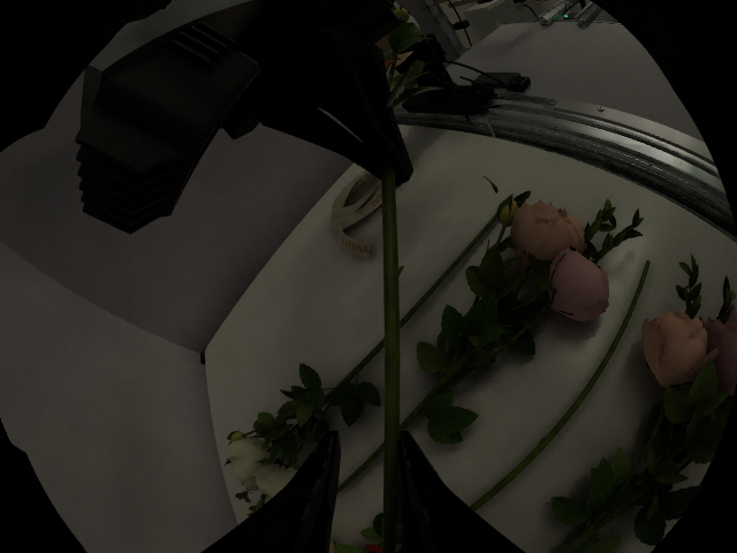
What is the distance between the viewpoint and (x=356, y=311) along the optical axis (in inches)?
13.29

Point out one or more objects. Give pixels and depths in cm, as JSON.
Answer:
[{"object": "beige ribbon", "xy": [344, 217], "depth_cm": 43.2}, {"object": "artificial flower", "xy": [390, 389], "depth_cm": 8.4}]

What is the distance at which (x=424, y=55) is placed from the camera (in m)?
0.316

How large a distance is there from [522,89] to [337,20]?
39.0cm

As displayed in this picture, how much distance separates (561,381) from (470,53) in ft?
2.433

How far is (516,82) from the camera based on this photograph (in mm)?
320

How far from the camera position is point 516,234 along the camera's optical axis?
20.2 centimetres

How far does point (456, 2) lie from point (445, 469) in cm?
89.8

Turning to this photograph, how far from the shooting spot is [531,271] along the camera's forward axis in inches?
8.19

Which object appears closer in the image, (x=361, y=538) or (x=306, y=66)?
(x=306, y=66)

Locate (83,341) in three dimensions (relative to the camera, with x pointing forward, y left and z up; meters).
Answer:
(0.313, 0.565, -0.129)

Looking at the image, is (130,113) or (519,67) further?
(519,67)

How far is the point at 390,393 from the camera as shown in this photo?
0.275ft

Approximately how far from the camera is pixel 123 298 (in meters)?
0.443

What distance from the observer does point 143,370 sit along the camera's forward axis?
41.2 centimetres

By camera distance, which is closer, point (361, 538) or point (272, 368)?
point (361, 538)

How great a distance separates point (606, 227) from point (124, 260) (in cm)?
75.8

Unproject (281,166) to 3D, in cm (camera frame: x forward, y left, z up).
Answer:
(51.8, 18.2, 23.0)
